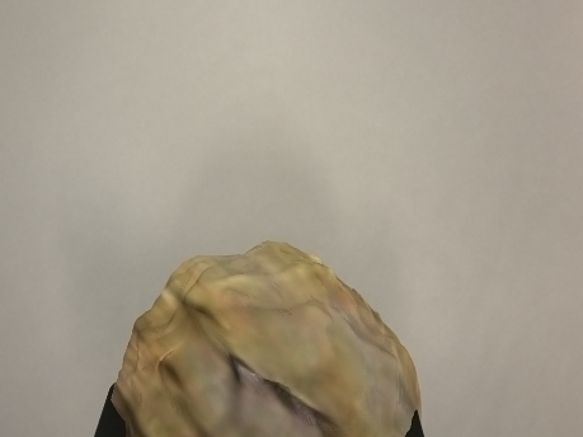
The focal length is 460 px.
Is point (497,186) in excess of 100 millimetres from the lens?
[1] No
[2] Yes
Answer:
2
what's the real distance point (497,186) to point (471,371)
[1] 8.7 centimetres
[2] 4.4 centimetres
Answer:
1
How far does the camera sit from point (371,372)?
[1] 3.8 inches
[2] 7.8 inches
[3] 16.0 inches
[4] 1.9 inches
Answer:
1
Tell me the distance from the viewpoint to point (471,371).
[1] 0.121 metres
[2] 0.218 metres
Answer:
2
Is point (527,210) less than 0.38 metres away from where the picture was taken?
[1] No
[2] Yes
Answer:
2
